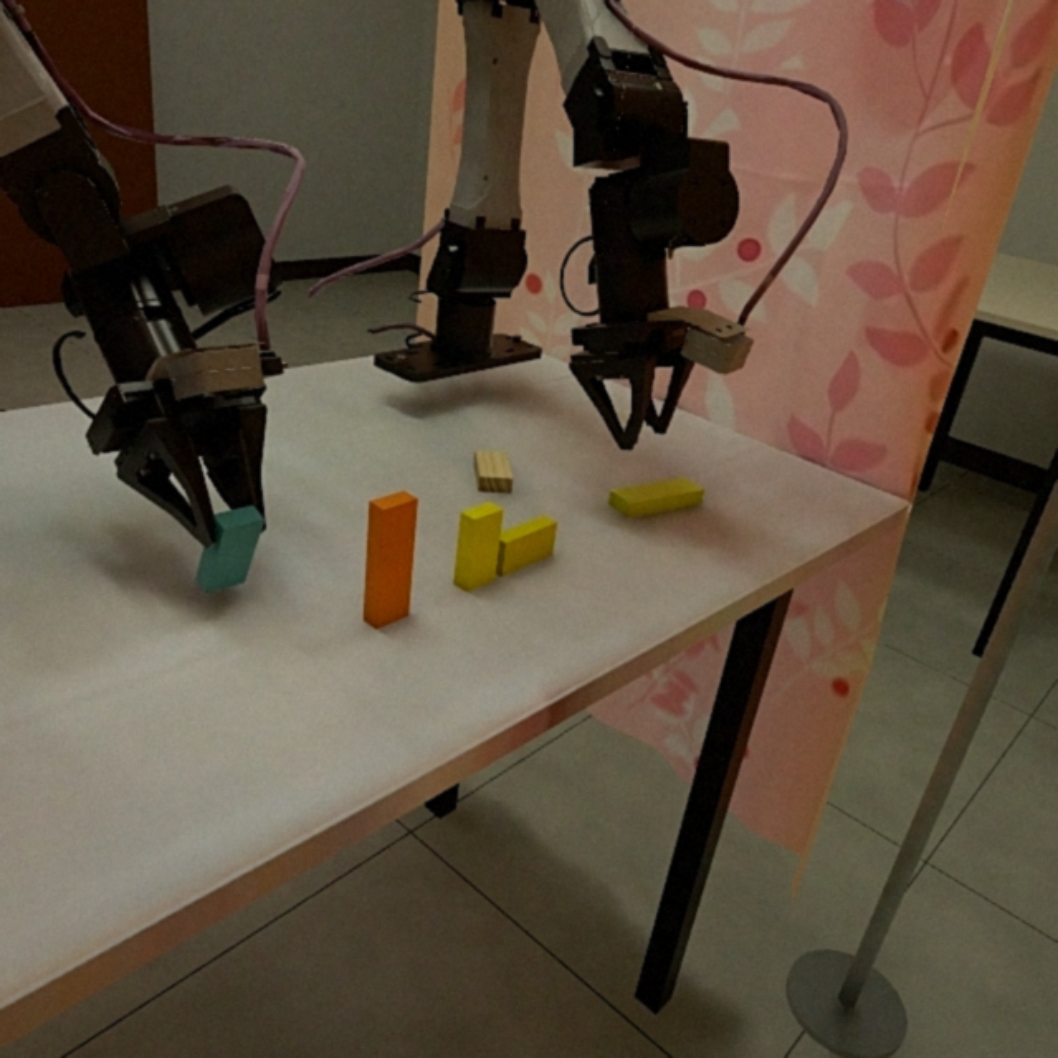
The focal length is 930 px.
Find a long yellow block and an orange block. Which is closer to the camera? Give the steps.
Long yellow block: at (637, 501), depth ≈ 80.7 cm
Orange block: at (395, 561), depth ≈ 59.5 cm
Compare the depths: 59.5 < 80.7
Closer: orange block
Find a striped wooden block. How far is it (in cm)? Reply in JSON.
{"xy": [500, 473], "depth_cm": 82.1}
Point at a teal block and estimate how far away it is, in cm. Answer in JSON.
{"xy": [238, 546], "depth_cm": 59.2}
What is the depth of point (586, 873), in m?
1.42
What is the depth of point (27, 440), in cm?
79.4
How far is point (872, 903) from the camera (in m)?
1.44
